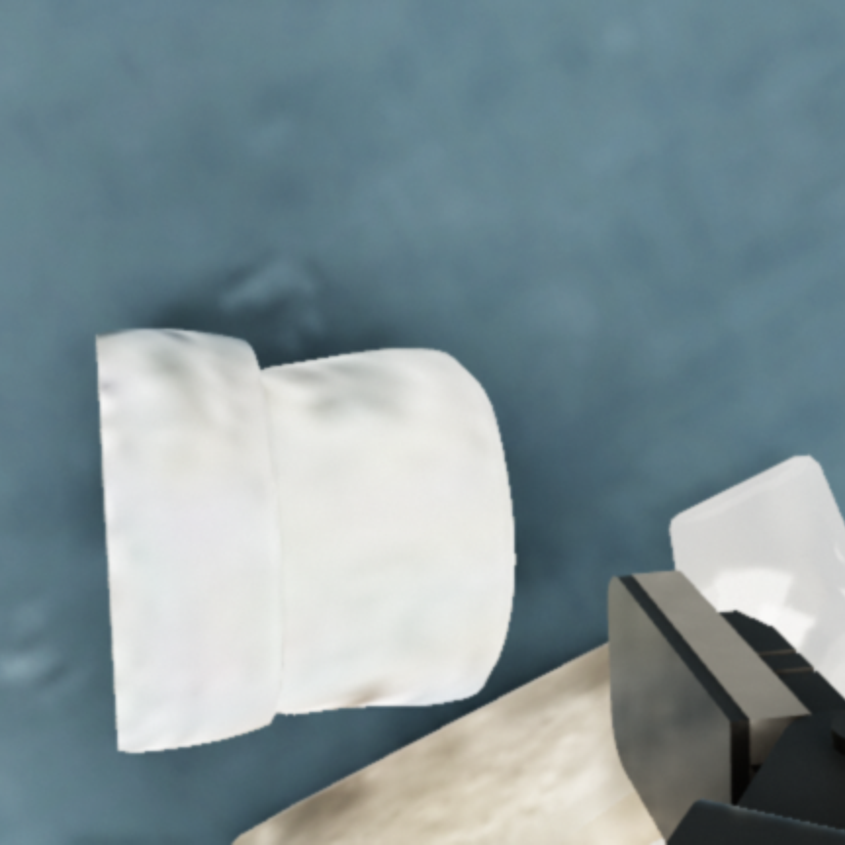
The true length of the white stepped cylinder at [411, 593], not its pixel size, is 5 centimeters.
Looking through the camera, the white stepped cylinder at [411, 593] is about 17 centimeters away.
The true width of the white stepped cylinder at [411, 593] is 3 centimeters.
